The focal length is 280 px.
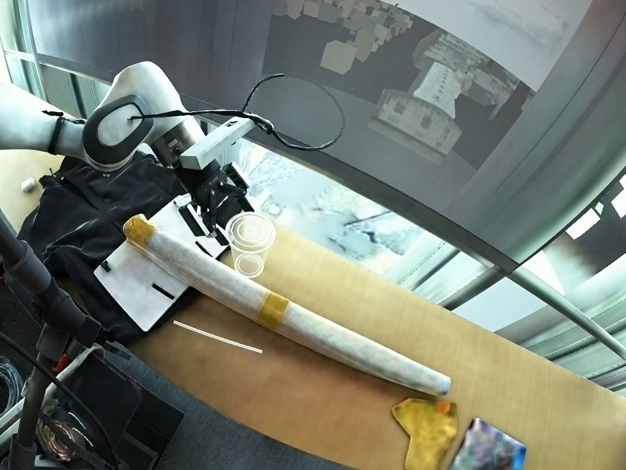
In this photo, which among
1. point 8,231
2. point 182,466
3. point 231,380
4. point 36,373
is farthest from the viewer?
point 182,466

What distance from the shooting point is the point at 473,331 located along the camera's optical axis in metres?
0.666

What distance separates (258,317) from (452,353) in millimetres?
498

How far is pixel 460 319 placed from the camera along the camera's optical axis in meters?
0.680

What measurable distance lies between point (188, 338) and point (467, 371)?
2.224 feet

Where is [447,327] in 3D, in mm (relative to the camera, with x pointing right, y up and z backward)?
(359, -245, -658)

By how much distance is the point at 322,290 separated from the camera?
0.639 metres

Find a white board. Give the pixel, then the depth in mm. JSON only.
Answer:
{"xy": [145, 309], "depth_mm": 493}

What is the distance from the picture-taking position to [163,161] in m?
0.389

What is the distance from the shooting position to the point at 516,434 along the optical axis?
1.646ft

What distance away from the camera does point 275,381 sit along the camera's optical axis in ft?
1.638

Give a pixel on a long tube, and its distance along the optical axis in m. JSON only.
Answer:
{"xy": [162, 249], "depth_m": 0.516}

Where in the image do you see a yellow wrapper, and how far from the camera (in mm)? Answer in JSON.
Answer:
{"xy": [427, 447], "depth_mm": 458}

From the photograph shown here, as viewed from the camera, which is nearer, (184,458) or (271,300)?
(271,300)

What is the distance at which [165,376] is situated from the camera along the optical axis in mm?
446

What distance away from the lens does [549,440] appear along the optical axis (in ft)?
1.610

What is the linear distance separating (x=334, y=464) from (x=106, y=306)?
110.0 centimetres

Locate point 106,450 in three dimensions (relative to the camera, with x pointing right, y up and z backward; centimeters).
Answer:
(-33.0, -34.3, -26.3)

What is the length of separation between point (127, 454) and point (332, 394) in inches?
33.04

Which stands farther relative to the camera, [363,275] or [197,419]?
[197,419]
